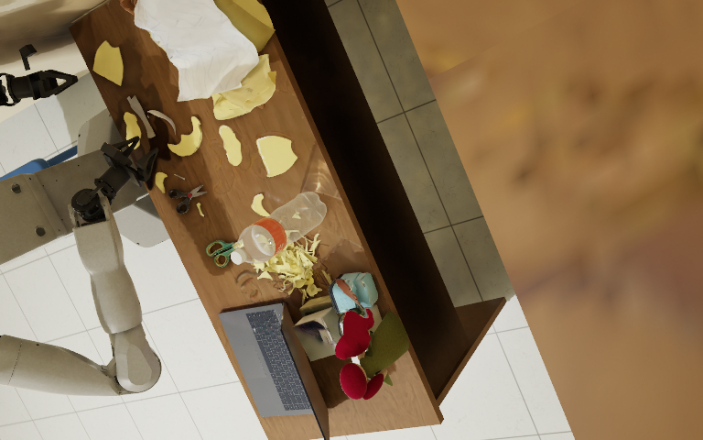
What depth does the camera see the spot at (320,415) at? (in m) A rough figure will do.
1.8 m

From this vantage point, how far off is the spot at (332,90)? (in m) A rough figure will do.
1.9 m

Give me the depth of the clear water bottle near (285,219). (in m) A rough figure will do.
1.6 m

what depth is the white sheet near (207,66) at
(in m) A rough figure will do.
1.7 m

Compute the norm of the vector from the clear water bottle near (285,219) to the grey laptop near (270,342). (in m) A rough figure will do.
0.5 m

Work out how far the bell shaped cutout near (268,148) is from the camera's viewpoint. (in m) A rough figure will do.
1.8 m

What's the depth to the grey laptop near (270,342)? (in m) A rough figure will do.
2.0 m

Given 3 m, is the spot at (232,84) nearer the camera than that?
yep

